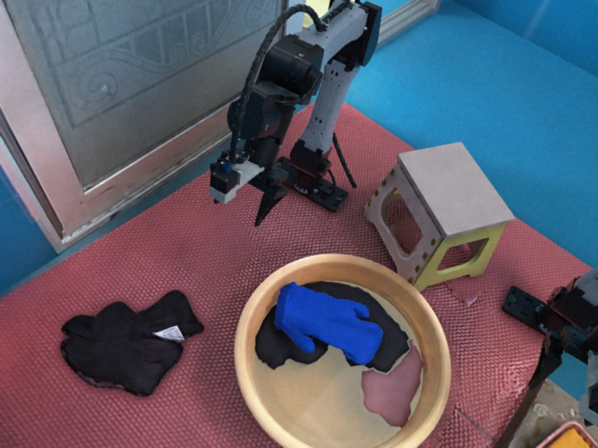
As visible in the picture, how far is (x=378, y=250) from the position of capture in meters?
1.069

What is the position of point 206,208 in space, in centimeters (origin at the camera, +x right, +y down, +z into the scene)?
(-21.4, -3.7, 108.1)

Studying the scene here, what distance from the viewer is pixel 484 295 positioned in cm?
103.1

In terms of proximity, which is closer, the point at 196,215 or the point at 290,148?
the point at 196,215

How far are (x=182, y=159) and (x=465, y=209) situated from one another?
0.653 meters

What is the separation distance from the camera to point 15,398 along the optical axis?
2.641 feet

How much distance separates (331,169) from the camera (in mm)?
1194

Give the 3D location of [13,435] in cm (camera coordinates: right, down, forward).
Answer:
(-47.4, 35.2, 77.3)

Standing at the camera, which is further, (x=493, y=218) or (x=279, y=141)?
(x=493, y=218)

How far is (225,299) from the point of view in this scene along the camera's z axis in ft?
3.134

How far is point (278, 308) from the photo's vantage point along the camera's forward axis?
0.845 meters

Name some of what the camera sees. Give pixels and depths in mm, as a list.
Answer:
- beige-orange basin (317, 404): 798 mm
- black cloth (136, 338): 871 mm
- pink cloth (400, 393): 818 mm
- folding stool (444, 171): 946 mm
- blue garment (320, 311): 847 mm

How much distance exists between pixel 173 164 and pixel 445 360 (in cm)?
73.1

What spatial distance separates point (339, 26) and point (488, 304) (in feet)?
2.178

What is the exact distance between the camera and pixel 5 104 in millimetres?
690

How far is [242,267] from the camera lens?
1.003 metres

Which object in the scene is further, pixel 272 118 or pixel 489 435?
pixel 489 435

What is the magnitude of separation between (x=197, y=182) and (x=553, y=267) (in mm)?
868
